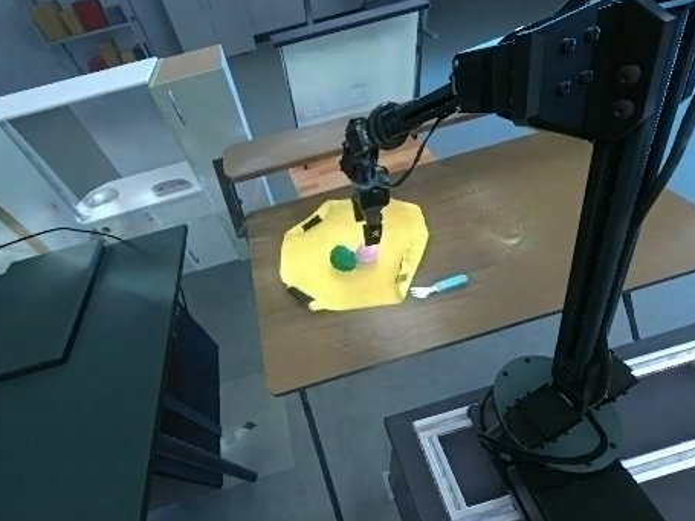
Of the two, the spot at pixel x=455, y=161 and the spot at pixel x=617, y=71, which one is farther back?
Answer: The spot at pixel x=455, y=161
Of the two, the spot at pixel x=617, y=52 and the spot at pixel x=194, y=471, which one is farther back?
Answer: The spot at pixel x=194, y=471
Of the two, the spot at pixel x=109, y=124 and the spot at pixel x=454, y=219, which one is farther back?
Answer: The spot at pixel x=109, y=124
Find the distance between the spot at pixel x=258, y=219 and the camera. Roughly is fine.
Answer: 0.71 metres
